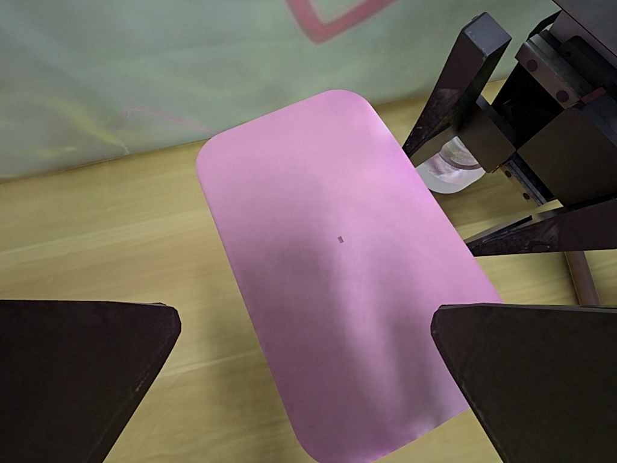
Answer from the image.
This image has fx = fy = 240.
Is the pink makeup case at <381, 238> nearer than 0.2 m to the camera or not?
yes
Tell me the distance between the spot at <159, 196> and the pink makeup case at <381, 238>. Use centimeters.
roughly 27.7 cm
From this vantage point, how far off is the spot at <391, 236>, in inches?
roughly 5.1 in
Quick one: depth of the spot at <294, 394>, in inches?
roughly 4.3 in
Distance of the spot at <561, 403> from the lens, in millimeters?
roughly 40 mm
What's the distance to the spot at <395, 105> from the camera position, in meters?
roughly 0.323 m
